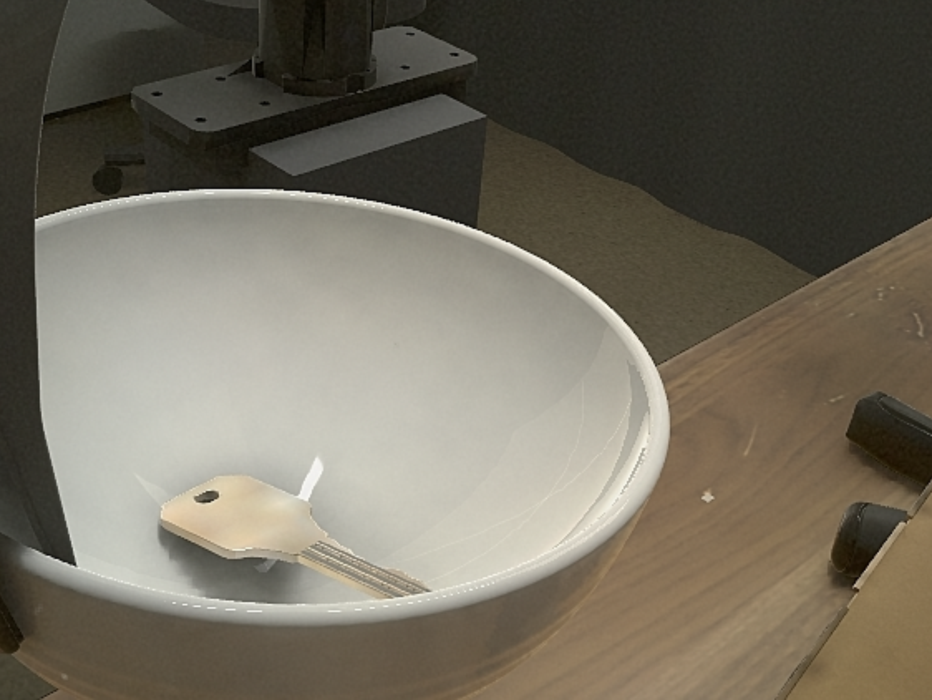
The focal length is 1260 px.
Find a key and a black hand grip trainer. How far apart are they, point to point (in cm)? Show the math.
Key: pixel (226, 523), depth ≈ 25.5 cm
Black hand grip trainer: pixel (926, 453), depth ≈ 46.1 cm
Gap across the image ≈ 20.9 cm
Depth gap = 46.1 - 25.5 = 20.6 cm
Straight-line distance = sqrt(gap across the image^2 + depth gap^2) = sqrt(20.9^2 + 20.6^2) = 29.3 cm
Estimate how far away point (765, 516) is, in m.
0.449
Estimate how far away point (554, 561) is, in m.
0.191
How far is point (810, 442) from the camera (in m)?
0.490
